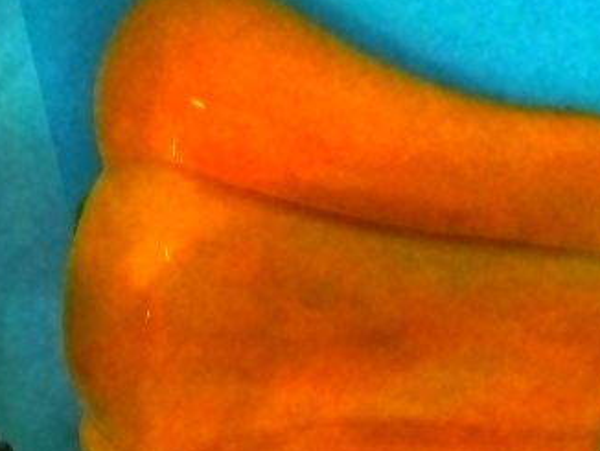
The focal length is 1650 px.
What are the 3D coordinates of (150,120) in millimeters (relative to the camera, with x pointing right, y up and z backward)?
(-14, 9, -152)

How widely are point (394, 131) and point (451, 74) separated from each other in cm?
1.4

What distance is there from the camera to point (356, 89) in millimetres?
155

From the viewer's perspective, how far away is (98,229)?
15.4cm

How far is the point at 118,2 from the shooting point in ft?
0.542

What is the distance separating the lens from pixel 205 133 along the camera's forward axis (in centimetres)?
15.1

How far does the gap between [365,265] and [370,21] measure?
0.026 metres

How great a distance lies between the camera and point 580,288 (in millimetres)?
159

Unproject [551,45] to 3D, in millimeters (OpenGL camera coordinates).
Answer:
(25, 18, -163)

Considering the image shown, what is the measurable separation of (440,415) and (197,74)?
0.041m

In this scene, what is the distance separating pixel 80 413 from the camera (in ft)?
0.623

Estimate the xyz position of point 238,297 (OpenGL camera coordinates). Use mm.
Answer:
(-6, -6, -150)

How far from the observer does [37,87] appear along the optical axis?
17.1 cm

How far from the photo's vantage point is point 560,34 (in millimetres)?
163

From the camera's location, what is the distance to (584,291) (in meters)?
0.159
